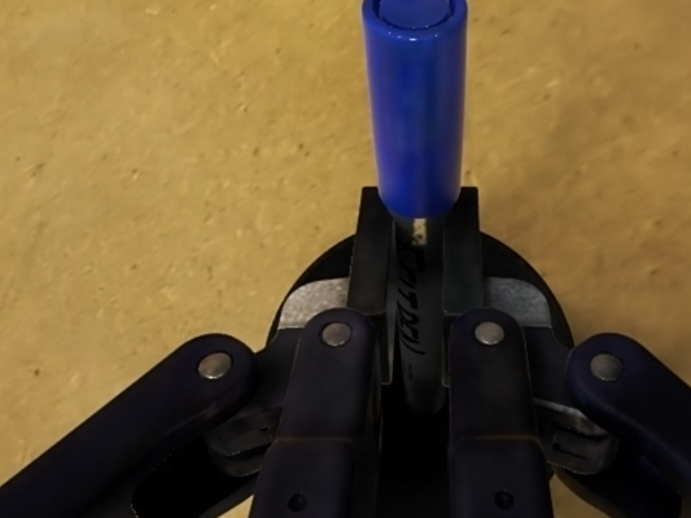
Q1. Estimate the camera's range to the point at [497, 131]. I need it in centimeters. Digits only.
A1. 28.1

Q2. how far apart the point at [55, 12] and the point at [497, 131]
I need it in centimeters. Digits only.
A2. 21.1

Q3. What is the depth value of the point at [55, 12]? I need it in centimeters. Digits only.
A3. 31.5

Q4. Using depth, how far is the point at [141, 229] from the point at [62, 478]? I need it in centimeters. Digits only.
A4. 21.5

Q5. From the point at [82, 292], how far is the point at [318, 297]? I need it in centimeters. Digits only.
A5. 20.8

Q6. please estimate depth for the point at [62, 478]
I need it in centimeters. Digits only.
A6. 9.7

